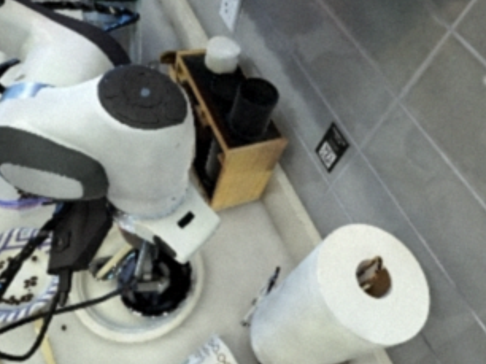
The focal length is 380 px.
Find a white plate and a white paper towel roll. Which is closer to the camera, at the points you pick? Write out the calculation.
White plate: at (113, 328), depth ≈ 59.9 cm
White paper towel roll: at (337, 310), depth ≈ 38.5 cm
Depths: 38.5 < 59.9
Answer: white paper towel roll
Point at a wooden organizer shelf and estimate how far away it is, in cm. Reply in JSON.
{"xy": [246, 178], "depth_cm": 72.7}
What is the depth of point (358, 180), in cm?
57.2
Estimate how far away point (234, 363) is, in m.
0.554
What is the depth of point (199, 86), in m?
0.704
